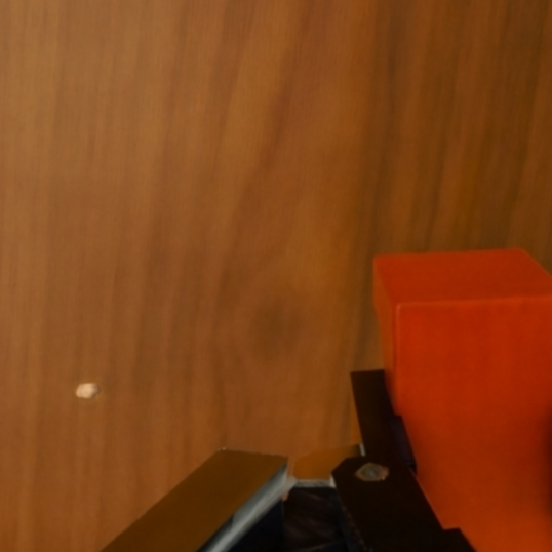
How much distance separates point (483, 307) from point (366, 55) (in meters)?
0.087

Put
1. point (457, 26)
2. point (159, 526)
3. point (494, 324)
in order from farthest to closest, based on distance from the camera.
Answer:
point (457, 26), point (494, 324), point (159, 526)

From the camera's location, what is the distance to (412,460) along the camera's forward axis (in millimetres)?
130

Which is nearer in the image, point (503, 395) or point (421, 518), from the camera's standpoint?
point (421, 518)

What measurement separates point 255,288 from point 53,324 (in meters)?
0.051

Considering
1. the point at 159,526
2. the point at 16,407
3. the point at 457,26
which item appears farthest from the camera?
the point at 16,407

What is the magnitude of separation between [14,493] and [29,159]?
8.7 centimetres

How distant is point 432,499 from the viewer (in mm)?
149

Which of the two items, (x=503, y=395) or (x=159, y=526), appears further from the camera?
(x=503, y=395)

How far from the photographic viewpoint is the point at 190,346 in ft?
0.728

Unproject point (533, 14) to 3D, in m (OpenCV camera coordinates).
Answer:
(0.060, -0.061, 0.202)

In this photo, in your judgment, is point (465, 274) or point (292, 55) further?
point (292, 55)

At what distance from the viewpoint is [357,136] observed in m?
0.209

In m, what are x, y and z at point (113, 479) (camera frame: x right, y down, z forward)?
(-0.042, 0.053, 0.231)

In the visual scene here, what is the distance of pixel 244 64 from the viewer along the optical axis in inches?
8.05

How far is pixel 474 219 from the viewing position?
0.214 m

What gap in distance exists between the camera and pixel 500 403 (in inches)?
5.67

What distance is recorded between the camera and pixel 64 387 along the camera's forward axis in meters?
0.224

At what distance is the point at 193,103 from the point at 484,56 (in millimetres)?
69

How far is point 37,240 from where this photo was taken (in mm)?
215

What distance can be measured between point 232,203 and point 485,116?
64mm

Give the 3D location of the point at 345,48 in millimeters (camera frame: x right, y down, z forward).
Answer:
(16, -53, 204)

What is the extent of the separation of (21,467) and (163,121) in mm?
97
